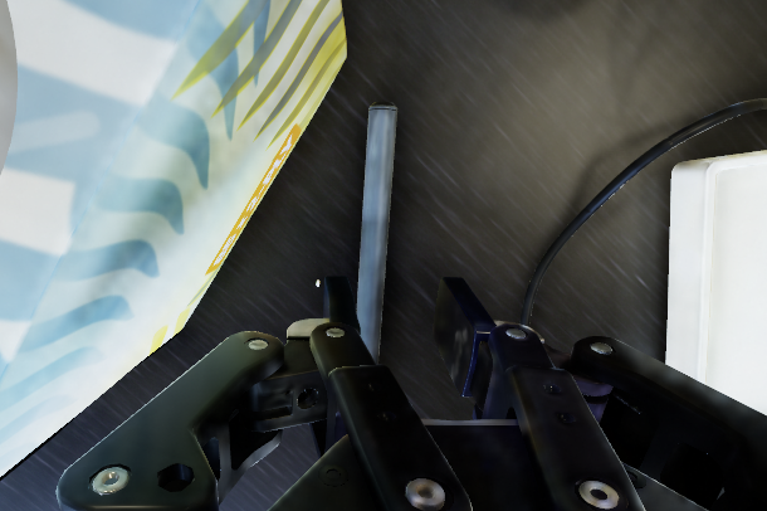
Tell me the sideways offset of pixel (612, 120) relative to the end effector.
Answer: 73 mm to the right
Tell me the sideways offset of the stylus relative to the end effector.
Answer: 5 mm to the left
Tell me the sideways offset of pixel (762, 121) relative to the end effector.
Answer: 119 mm to the right
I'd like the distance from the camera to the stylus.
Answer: Roughly 174 mm
